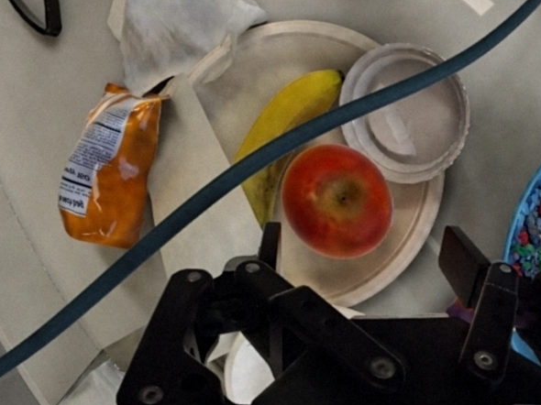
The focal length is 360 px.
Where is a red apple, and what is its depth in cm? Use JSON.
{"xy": [321, 189], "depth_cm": 19.6}
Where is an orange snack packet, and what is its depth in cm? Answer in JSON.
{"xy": [110, 154], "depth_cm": 25.2}
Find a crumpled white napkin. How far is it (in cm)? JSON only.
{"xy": [184, 9], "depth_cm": 24.5}
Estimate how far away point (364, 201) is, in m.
0.20
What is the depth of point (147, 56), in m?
0.27
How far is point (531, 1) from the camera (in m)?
0.15
